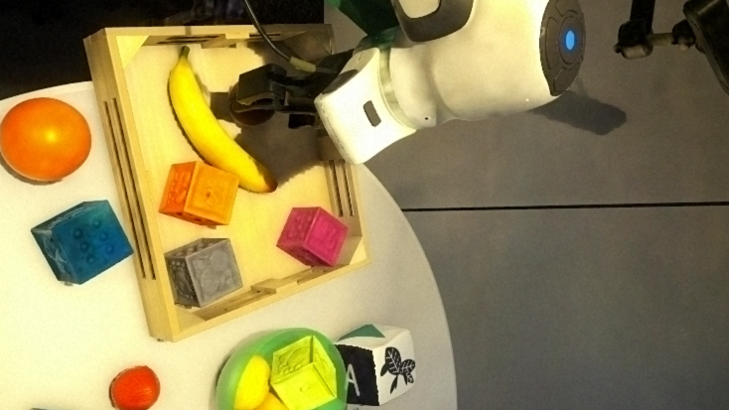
How far from the camera would you say the yellow banana at <197, 127> is?
=> Approximately 64.3 cm.
How far from the camera would you say the orange fruit at <63, 138> is?
=> Approximately 51.5 cm.
How far from the camera would you say the orange block at <215, 190> is?
=> Approximately 63.6 cm.
How far from the camera would you say the grey block at <197, 275> is?
=> Approximately 62.0 cm.
How far from the camera would you say the pink block at <316, 229> is?
=> Approximately 73.0 cm.
How far from the camera would you say the yellow-green block at <295, 365> is?
=> Approximately 67.2 cm.
What's the distance to the surface at <481, 264> from the camera position?
=> Approximately 131.6 cm.
